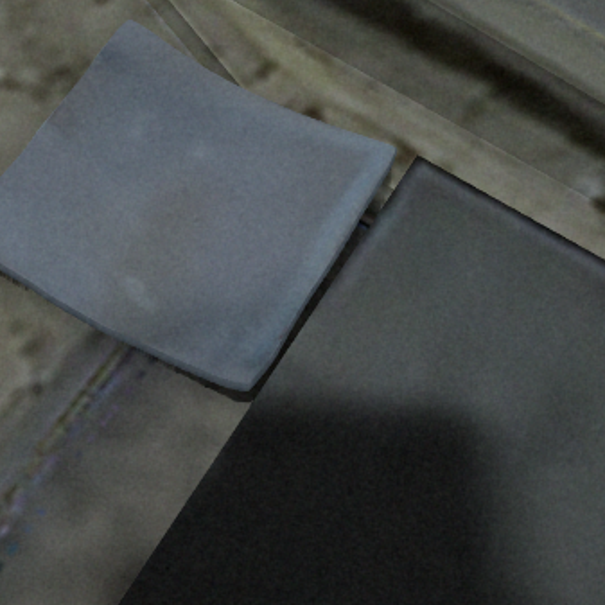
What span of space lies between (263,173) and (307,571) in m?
0.155

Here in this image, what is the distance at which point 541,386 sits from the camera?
0.616ft

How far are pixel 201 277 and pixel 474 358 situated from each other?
11.2 cm

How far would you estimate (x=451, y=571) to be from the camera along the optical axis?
16.9 cm

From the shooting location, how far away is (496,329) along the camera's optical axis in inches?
7.54

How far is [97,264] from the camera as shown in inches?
11.24

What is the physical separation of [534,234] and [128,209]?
4.90 inches

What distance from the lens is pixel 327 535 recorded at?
6.61 inches

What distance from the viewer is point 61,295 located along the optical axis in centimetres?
28.0

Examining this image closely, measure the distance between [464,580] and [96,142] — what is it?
0.171 metres

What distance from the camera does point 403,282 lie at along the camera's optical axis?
7.58 inches

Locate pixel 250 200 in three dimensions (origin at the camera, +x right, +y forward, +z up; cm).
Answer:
(-1.3, 29.8, 2.6)

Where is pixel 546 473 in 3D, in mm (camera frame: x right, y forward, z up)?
(38, 180, -26)

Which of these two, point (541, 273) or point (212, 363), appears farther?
point (212, 363)

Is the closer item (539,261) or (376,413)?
(376,413)

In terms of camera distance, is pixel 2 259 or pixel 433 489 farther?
pixel 2 259

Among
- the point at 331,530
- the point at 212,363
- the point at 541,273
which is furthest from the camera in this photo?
the point at 212,363

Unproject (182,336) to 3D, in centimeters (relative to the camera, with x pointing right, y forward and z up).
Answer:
(-2.8, 27.6, -0.8)

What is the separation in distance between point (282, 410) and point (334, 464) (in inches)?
0.44

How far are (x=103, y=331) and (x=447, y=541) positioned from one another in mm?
131

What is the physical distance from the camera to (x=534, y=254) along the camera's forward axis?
201 mm

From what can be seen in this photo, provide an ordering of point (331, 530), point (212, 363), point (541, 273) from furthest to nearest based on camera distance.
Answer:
point (212, 363), point (541, 273), point (331, 530)

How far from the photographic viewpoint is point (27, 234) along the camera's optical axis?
0.933 ft
